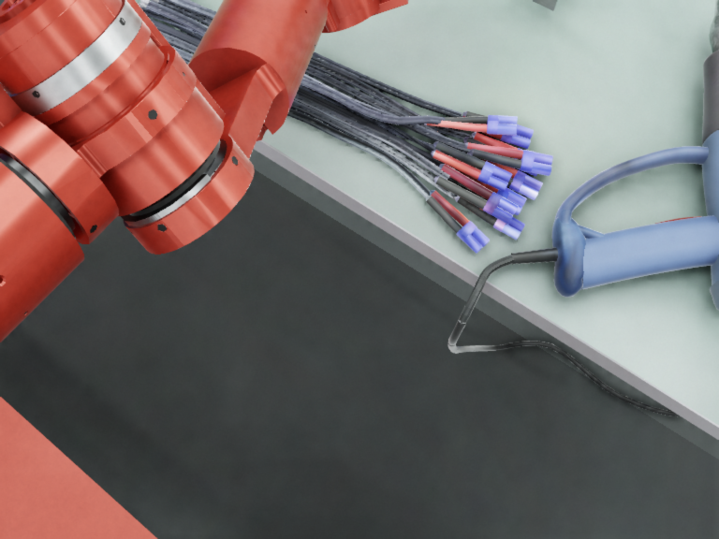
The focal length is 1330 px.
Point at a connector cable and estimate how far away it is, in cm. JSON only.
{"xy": [510, 127], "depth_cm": 109.8}
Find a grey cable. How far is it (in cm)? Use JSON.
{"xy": [324, 91], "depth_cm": 110.1}
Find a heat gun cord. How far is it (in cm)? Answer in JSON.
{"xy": [481, 284], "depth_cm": 106.1}
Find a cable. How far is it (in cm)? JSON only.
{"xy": [318, 106], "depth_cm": 110.5}
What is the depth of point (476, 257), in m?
1.087
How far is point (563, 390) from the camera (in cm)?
184.7
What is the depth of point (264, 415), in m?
1.785
